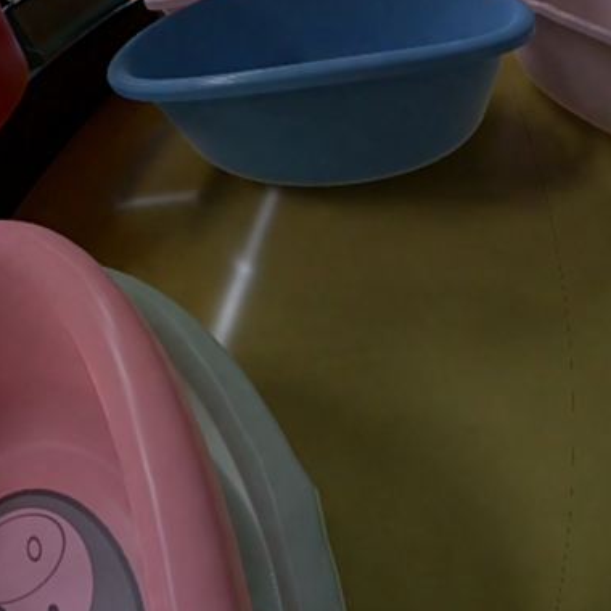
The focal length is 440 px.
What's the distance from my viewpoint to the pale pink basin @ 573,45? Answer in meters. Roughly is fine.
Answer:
0.30 m
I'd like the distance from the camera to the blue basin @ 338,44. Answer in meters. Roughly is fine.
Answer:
0.47 m
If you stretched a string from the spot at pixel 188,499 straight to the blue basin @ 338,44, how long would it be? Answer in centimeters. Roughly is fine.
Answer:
54 cm
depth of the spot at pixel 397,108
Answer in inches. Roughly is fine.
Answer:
10 in
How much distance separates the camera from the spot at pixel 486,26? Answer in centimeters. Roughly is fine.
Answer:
33 cm
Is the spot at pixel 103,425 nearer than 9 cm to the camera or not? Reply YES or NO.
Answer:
NO
